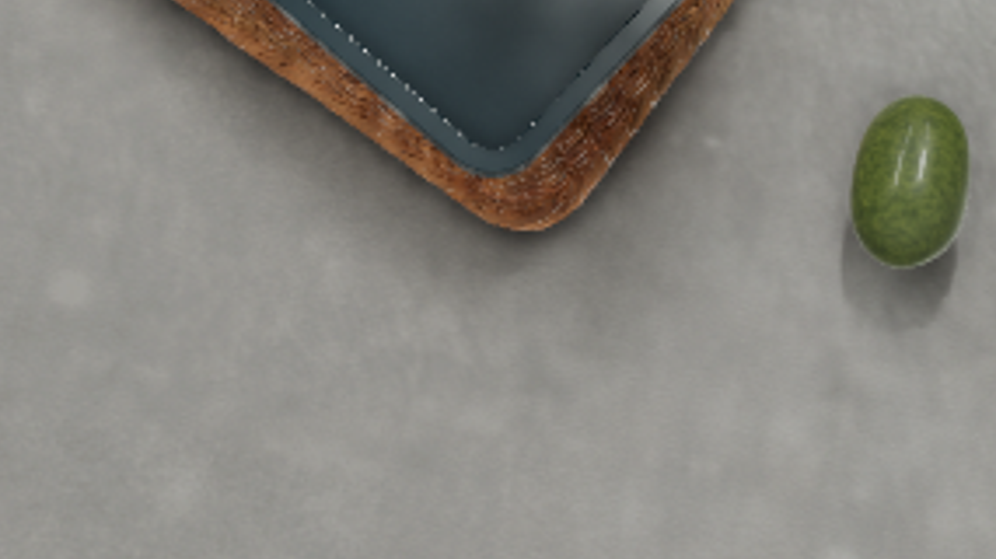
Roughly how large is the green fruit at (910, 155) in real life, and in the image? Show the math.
Real size ≈ 8.3 cm
Edge pixels: (910, 95), (910, 269)
Apparent size = 269 − 95 = 174 px
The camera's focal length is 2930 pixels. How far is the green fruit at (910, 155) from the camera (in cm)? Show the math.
Depth = focal length × real size / apparent size = 2930 × 8.3 / 174 = 139.8 cm
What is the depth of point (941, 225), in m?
1.37
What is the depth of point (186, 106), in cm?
140.5
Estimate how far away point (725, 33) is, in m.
1.44
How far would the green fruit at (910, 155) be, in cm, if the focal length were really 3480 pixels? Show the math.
Depth = focal length × real size / apparent size = 3480 × 8.3 / 174 = 166.0 cm
